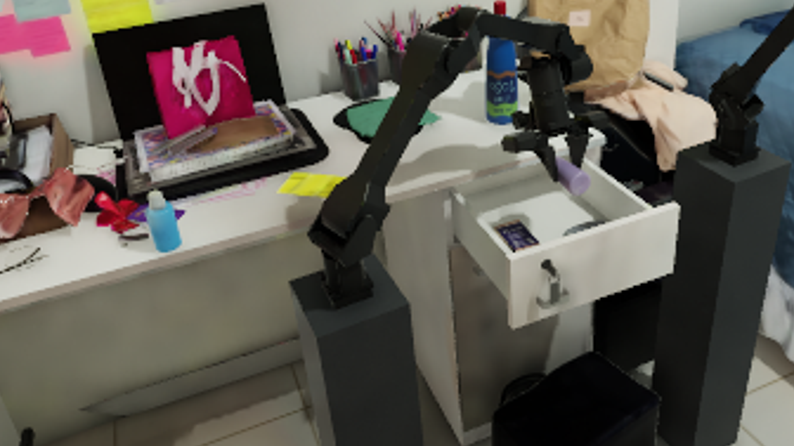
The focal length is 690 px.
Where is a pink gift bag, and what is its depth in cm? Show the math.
Position in the image: (204, 95)
Endpoints: (156, 96), (245, 74)
Size in pixels = sqrt((245 - 156)^2 + (96 - 74)^2) = 92 px
Actual size: about 17.7 cm
Distance from the camera = focal length * actual size / size in pixels = 690 * 17.7 / 92 = 132.8 cm
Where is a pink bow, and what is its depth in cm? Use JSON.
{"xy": [60, 189], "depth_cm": 116.1}
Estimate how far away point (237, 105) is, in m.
1.445
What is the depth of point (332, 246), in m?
0.961
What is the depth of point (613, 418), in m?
1.443
